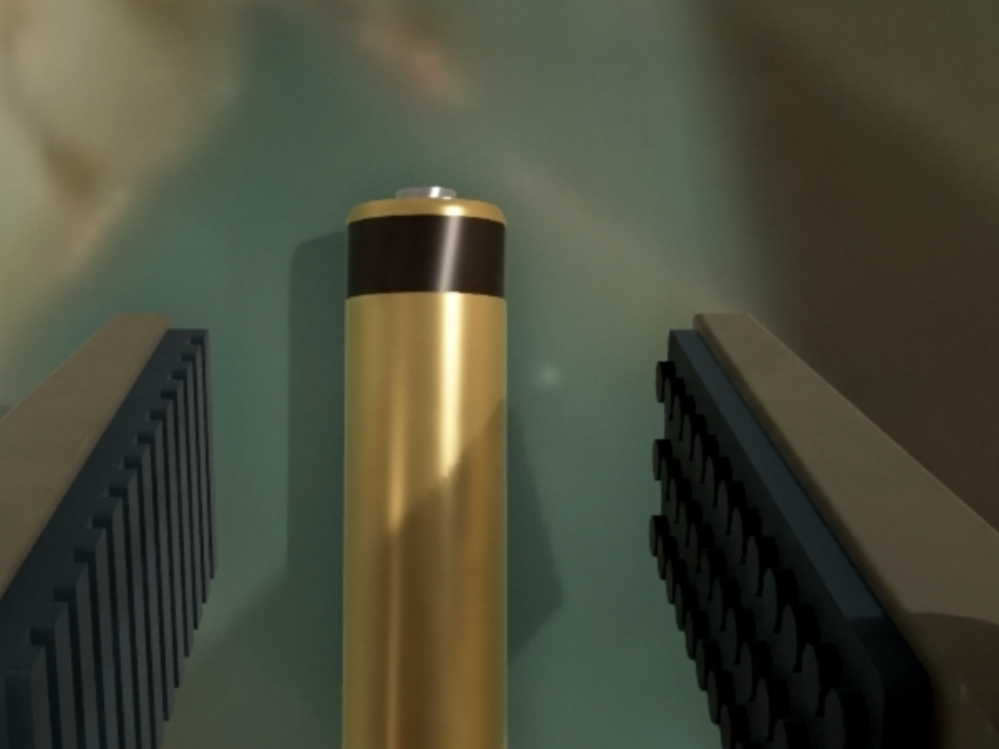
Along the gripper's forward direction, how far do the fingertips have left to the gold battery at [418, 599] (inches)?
0.2 inches
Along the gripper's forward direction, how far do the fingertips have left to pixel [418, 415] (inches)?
0.4 inches
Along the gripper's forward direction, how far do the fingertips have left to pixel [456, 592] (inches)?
0.2 inches
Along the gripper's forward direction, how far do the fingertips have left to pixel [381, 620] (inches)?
0.2 inches
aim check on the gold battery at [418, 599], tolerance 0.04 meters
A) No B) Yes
B)
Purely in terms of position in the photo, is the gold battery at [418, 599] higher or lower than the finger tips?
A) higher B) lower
B)
